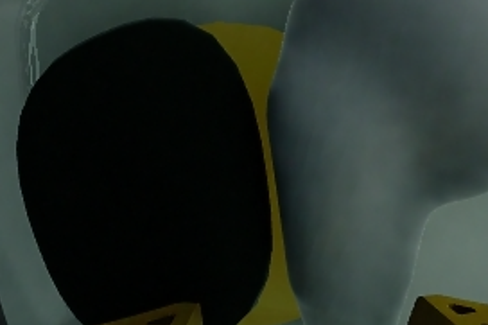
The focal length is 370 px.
What's the approach distance from the fingertips to the point at x=121, y=281 in inches?
Approx. 0.5 inches.
Do I correct left or right to get aligned with the point at x=121, y=281?
Left.
